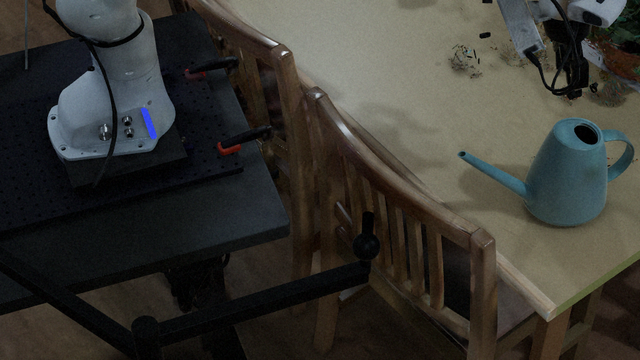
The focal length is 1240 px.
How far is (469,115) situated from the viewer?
92.38 inches

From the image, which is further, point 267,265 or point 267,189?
point 267,265

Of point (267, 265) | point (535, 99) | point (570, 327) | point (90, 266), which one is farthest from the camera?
point (267, 265)

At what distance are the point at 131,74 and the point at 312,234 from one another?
797 mm

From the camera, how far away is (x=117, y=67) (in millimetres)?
2061

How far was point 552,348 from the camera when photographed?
2253mm

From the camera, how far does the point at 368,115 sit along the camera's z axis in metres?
2.348

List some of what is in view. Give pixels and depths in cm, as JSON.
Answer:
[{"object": "blue watering can", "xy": [577, 182], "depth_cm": 208.9}]

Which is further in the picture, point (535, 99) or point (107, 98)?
point (535, 99)

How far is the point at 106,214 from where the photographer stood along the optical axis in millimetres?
2126

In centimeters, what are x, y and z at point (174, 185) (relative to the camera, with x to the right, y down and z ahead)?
(-25.4, 0.9, 215.1)

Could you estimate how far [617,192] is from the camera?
2.218m

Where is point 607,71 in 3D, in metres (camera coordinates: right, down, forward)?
(0.563, -0.212, 2.421)

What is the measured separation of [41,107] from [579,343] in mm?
1292

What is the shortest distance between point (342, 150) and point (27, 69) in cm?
63.8

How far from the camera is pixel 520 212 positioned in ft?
7.183

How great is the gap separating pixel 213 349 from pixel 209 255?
734 millimetres

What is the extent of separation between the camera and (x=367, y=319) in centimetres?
293.0
